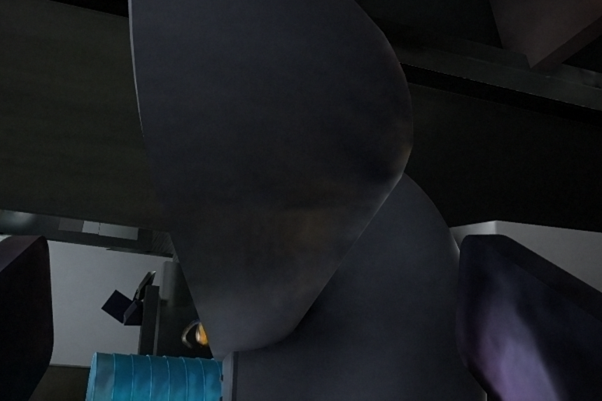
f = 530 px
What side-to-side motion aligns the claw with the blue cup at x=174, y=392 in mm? left: 53mm
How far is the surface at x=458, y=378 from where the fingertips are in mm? around 98mm
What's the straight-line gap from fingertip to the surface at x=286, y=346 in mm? around 75mm
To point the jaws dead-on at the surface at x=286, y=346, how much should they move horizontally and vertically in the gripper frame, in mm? right: 13mm / down: 45mm
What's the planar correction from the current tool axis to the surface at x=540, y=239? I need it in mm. right: 106mm / down: 22mm
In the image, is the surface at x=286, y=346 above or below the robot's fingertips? below
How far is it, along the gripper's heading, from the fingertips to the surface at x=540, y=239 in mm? around 91mm
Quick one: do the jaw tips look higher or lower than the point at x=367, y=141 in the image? lower
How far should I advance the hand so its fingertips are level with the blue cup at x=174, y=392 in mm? around 357mm
